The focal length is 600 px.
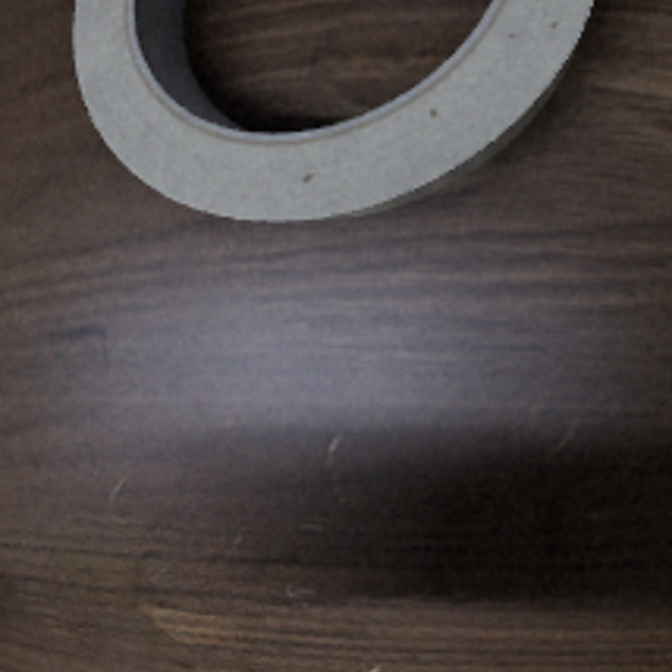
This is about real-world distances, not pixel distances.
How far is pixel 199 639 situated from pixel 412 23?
0.615ft

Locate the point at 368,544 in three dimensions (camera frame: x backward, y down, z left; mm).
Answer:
(-154, 56, -8)

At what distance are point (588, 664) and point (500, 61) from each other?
16.0 cm

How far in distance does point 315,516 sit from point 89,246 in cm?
9.8

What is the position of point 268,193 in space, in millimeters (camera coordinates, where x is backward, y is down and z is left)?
(-118, -28, 14)

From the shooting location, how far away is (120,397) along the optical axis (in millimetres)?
166

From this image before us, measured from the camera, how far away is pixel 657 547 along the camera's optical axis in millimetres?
132

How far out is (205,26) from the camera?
140mm

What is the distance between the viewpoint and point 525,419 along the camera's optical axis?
136 mm

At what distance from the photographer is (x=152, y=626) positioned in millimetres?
184

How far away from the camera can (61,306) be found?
0.167m

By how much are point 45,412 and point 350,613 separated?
0.113 m

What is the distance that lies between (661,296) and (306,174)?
8.2cm

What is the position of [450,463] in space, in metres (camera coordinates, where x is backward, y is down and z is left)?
(-0.143, 0.031, -0.028)

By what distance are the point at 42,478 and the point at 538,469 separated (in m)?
0.157

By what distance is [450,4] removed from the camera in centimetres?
12.3

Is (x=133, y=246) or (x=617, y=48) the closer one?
(x=617, y=48)

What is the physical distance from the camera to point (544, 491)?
0.452 feet

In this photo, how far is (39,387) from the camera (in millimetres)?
175
